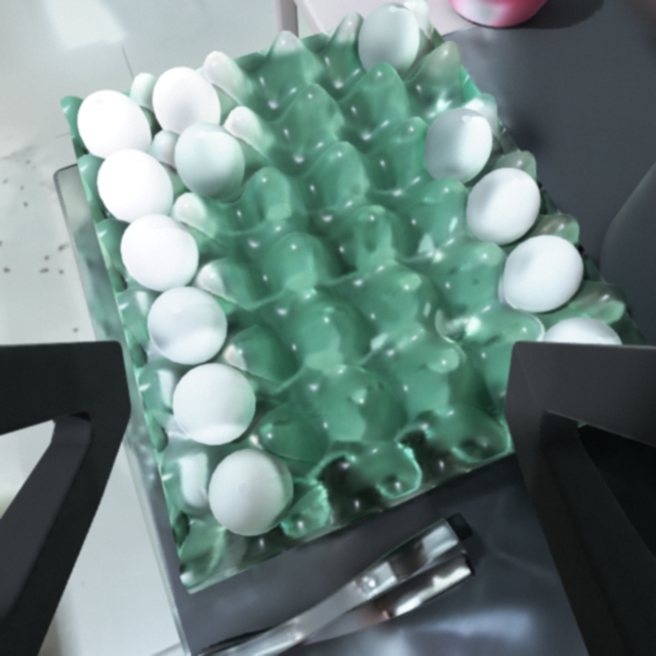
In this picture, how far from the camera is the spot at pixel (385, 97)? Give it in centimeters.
Approximately 35.4 centimeters.
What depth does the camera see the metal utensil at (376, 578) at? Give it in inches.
Approximately 12.4 inches.
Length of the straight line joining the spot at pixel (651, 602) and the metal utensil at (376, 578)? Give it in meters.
Approximately 0.282 meters.
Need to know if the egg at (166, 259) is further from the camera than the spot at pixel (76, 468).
Yes.
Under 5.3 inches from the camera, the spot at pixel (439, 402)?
No.
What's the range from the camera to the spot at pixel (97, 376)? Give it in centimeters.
Approximately 7.9 centimeters.
